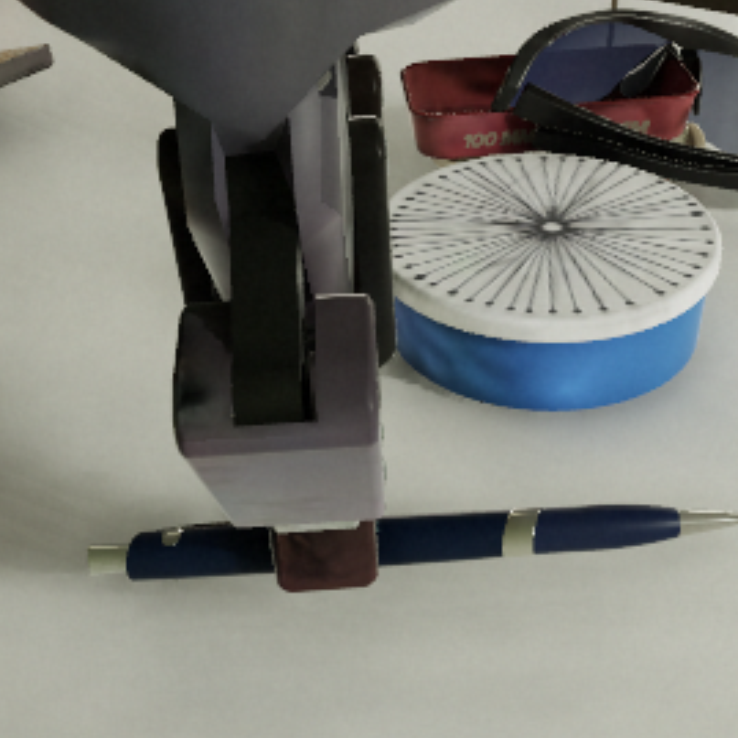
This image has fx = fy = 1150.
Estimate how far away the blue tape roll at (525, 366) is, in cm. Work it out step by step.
True size ≈ 8.4 cm
Opposite edges: (401, 353), (691, 353)
Size in pixels = 691 − 401 = 290 px
Distance from the camera = focal length × true size ÷ size in pixels = 1150 × 8.4 ÷ 290 = 33.3 cm
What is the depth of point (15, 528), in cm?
29.5
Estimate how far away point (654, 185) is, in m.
0.360
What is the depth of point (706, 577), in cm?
27.5
